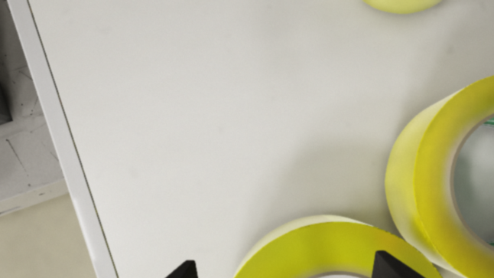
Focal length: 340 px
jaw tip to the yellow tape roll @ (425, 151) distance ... 11.0 centimetres
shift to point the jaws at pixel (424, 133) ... right: 7.7 centimetres / up: 1.7 centimetres
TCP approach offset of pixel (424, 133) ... 8.4 centimetres
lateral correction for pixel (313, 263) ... right
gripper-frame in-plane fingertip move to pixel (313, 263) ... right: 1.7 centimetres / down: 4.2 centimetres
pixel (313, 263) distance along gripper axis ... 4.9 centimetres
